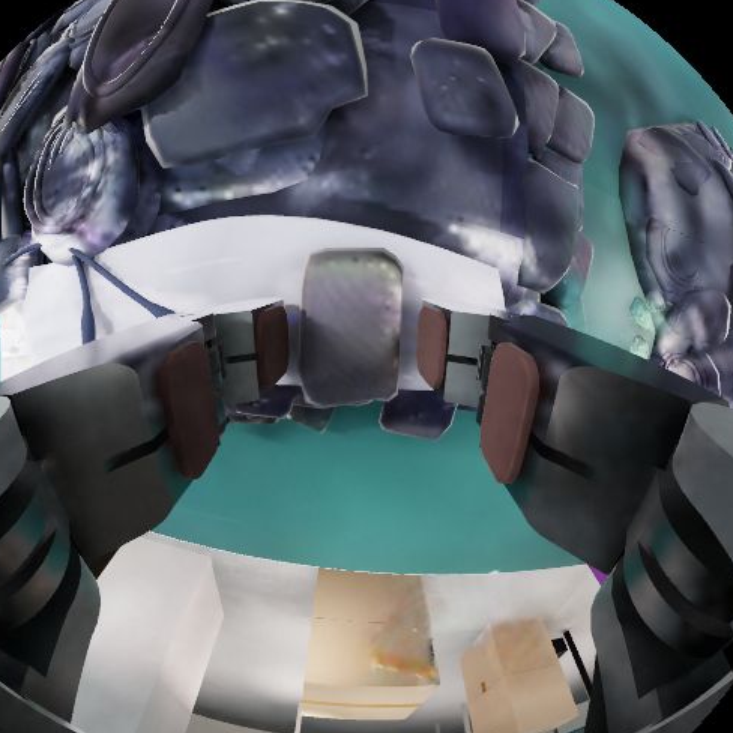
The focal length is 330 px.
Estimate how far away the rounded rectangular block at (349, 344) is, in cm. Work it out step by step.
True size ≈ 7.1 cm
Endpoints: (347, 403), (353, 248)
Apparent size = sqrt((353 - 347)^2 + (403 - 248)^2) = 155 px
Depth = focal length * true size / apparent size = 330 * 7.1 / 155 = 15.1 cm
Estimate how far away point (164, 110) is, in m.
0.09
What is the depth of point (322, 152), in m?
0.14
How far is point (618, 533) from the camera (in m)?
0.04
